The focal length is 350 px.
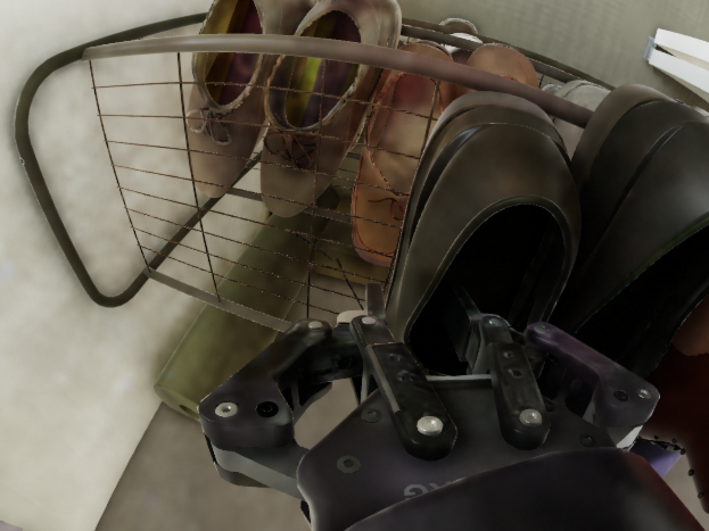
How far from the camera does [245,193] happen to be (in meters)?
0.523

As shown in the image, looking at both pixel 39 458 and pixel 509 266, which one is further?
pixel 39 458

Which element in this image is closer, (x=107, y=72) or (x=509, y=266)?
(x=509, y=266)

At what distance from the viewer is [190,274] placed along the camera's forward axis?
534 mm

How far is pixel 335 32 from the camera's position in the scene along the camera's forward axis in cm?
29.8

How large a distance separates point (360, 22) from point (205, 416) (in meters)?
0.287

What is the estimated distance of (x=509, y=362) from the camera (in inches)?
3.67

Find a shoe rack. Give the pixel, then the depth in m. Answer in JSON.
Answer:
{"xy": [345, 52], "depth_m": 0.165}

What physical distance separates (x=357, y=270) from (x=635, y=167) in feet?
2.062

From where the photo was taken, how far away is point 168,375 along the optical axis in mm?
446

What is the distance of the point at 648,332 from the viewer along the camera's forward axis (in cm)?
16.8

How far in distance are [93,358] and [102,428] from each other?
118mm

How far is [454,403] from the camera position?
85 mm

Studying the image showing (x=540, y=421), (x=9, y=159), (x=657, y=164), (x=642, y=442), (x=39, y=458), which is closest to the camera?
(x=540, y=421)

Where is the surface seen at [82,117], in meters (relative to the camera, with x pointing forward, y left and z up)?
(0.239, 0.260, 0.139)

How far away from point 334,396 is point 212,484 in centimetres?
25.6

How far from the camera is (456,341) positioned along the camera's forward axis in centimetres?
14.7

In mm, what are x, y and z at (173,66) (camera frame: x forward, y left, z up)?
(335, 222, 242)
